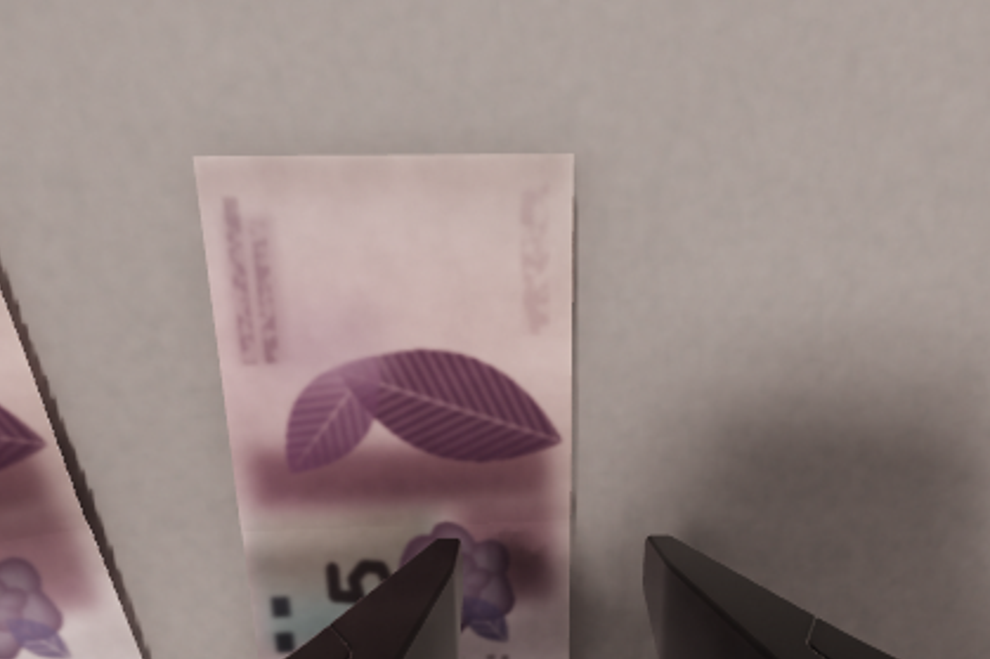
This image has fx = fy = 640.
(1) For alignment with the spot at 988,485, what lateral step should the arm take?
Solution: 9 cm to the right
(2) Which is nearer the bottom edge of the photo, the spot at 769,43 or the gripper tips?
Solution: the gripper tips
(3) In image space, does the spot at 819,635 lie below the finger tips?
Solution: yes
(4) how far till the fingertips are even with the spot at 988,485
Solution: 2 cm
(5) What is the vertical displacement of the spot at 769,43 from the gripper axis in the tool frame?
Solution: 9 cm up
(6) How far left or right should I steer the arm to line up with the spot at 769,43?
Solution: 4 cm to the right
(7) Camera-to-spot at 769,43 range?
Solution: 11 cm
